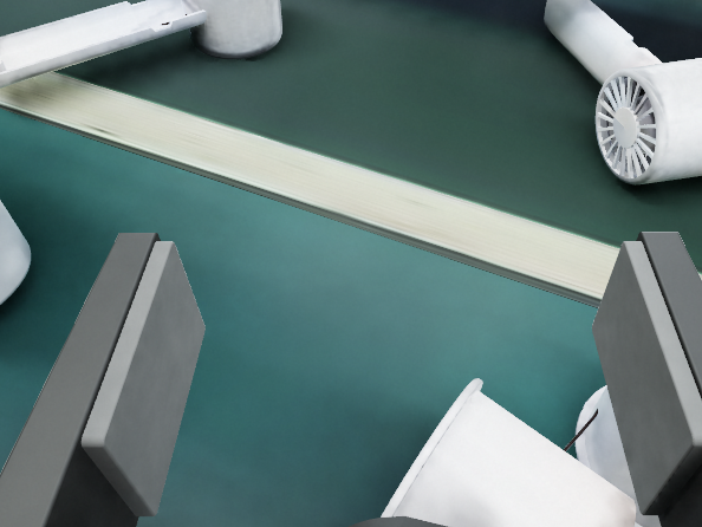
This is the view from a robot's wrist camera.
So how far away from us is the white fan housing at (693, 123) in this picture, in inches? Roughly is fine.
10 in

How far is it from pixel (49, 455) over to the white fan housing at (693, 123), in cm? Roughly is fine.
27 cm

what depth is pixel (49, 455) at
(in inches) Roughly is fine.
3 in

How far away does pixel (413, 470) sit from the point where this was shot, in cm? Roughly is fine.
16 cm

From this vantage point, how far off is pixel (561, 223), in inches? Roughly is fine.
11 in

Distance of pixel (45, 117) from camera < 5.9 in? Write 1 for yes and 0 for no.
0

